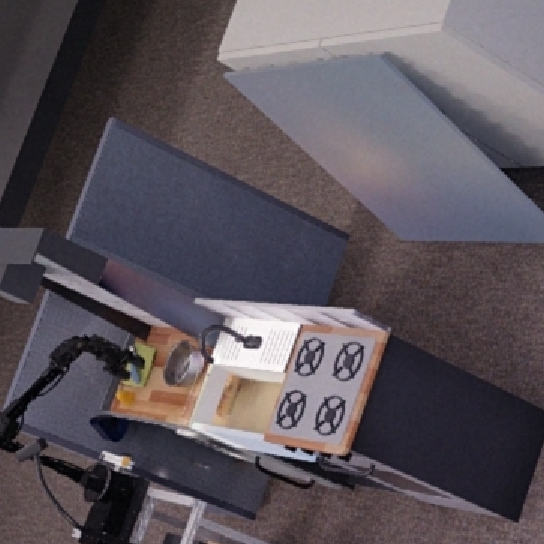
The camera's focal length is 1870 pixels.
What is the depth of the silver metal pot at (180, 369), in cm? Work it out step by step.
Actual size ≈ 11.1 cm
Edge pixels: (173, 386), (191, 344)
Size in pixels = √((191 - 173)² + (386 - 344)²) = 46 px
Distance = focal length × actual size / size in pixels = 1870 × 11.1 / 46 = 451.2 cm
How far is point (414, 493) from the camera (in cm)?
437.7
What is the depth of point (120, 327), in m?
4.728
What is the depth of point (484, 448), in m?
4.175
